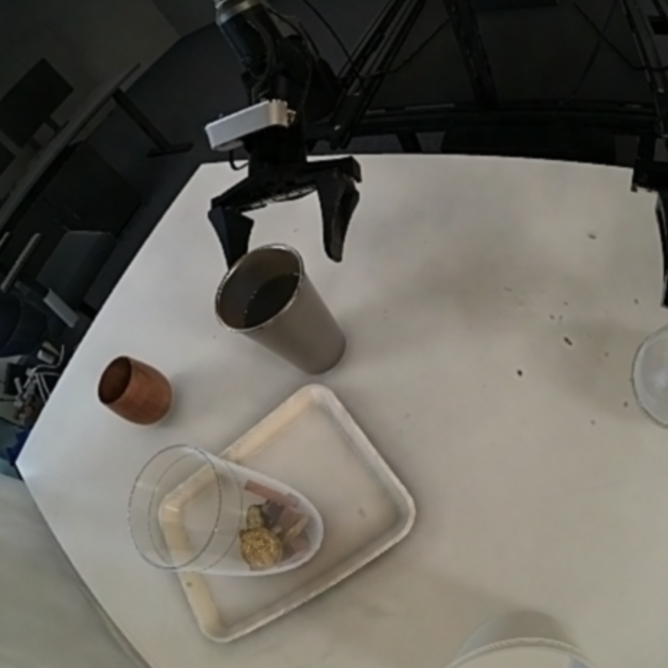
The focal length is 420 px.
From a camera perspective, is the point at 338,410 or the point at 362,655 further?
the point at 338,410

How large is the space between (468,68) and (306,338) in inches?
17.79

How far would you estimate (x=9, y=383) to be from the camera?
1623mm

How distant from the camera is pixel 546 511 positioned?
28.4 centimetres

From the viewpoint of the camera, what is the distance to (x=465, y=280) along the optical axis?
412 millimetres

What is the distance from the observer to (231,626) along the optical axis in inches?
12.84

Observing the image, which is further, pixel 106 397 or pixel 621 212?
pixel 106 397

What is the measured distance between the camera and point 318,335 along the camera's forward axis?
0.379 m

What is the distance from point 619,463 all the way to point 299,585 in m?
0.284

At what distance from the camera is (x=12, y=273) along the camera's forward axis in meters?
1.135

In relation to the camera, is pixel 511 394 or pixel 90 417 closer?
pixel 511 394

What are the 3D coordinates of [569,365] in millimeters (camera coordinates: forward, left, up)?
(328, -204, -31)

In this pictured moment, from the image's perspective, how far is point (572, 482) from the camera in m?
0.285

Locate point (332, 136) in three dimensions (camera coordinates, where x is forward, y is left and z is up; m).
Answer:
(0.622, -0.003, 0.314)

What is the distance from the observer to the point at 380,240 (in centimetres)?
48.5

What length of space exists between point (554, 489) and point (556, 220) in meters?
0.267

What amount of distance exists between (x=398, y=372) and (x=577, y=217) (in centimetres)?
25.1
